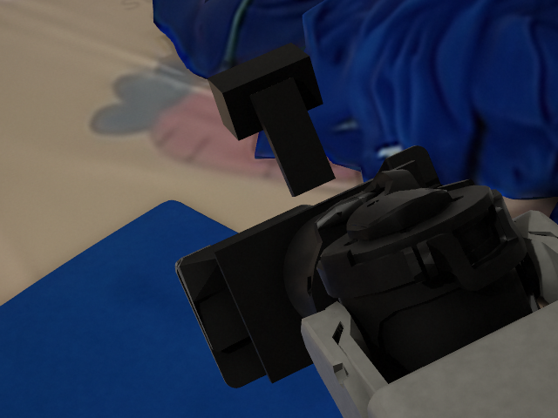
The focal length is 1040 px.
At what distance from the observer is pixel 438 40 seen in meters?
0.77

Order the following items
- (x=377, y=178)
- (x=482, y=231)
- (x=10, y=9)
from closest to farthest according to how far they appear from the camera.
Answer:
(x=482, y=231), (x=377, y=178), (x=10, y=9)

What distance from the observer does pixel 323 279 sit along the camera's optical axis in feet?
1.14

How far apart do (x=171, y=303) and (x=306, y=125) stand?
0.998 ft

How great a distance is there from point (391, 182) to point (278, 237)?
0.333ft

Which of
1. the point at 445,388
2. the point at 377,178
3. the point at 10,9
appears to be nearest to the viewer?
the point at 445,388

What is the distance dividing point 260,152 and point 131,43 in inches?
9.03

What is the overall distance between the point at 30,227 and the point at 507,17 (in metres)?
0.39

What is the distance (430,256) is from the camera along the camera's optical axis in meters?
0.31

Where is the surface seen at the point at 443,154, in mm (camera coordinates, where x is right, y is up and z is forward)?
(120, 40, 760)

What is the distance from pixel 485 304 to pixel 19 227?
1.800 ft

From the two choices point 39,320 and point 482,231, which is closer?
point 482,231

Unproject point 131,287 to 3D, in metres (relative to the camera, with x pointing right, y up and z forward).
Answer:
(-0.105, -0.056, 0.737)

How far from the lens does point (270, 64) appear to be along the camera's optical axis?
0.46 meters

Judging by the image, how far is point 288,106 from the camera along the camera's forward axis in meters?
0.45

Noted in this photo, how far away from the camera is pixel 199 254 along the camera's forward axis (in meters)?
0.48

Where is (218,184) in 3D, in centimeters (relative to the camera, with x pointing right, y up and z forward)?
(-4.9, 2.0, 83.4)

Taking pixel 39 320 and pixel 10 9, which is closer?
pixel 39 320

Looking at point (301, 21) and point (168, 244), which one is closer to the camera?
point (168, 244)

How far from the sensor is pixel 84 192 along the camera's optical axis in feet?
2.75

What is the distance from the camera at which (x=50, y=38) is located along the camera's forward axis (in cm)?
102.2

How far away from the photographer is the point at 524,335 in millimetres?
295

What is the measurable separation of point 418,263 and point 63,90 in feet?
2.29
